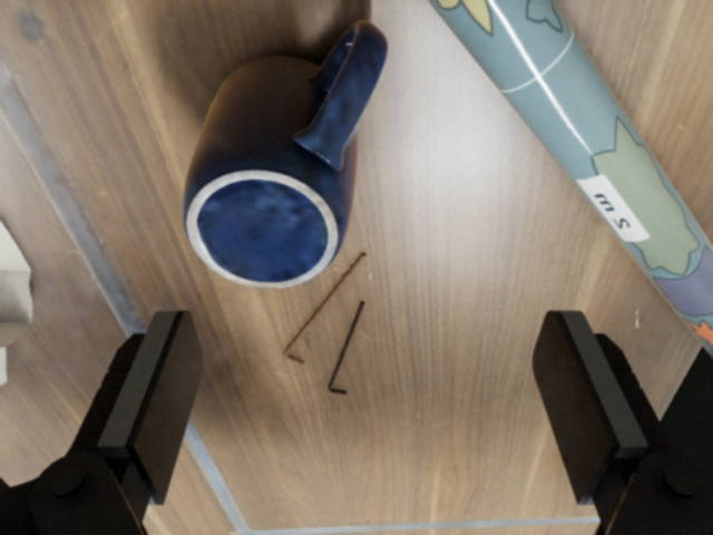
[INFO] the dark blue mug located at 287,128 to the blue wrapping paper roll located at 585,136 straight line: 15.5 centimeters.
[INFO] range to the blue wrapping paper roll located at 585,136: 26.1 centimeters.
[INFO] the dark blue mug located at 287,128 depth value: 21.3 centimeters.
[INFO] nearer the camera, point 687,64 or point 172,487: Point 687,64.
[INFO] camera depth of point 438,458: 54.1 centimeters.
